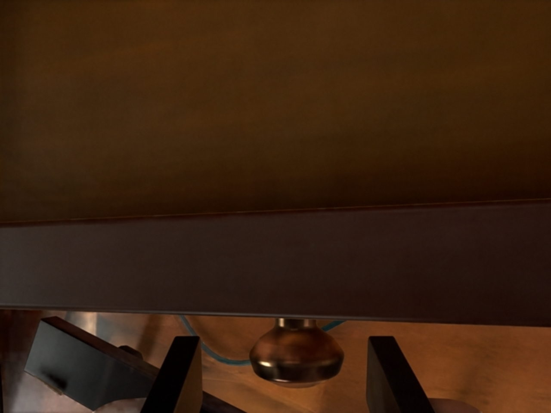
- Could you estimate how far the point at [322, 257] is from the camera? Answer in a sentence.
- I'd estimate 7.4cm.
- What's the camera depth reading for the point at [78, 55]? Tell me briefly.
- Somewhere near 19.2cm.
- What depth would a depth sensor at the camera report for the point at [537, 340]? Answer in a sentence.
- That's 52.2cm.
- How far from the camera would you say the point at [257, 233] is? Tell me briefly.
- Estimated at 7.7cm.
